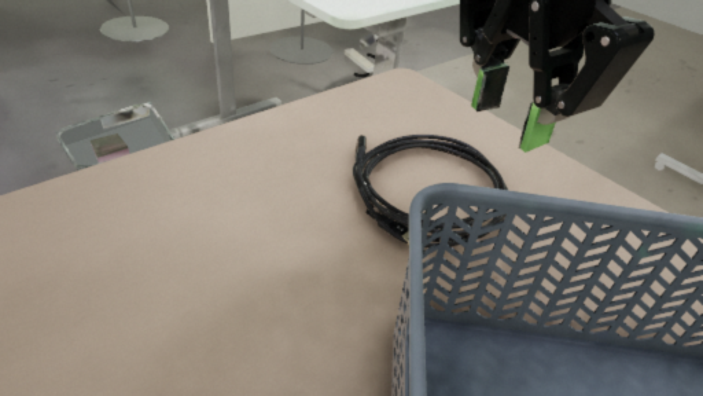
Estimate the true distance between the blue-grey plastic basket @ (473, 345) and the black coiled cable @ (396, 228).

Approximately 121 millimetres.

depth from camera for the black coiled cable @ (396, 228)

420 millimetres or so.

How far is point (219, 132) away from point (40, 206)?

My estimate is 187 millimetres.

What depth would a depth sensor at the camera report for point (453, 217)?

About 291 millimetres from the camera.

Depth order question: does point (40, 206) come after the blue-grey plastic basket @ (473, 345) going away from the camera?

yes

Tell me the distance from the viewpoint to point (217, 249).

It's about 393 millimetres away.

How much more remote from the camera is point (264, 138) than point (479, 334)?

170 millimetres more distance.

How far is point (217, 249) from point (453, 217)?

Best guess: 207 millimetres.

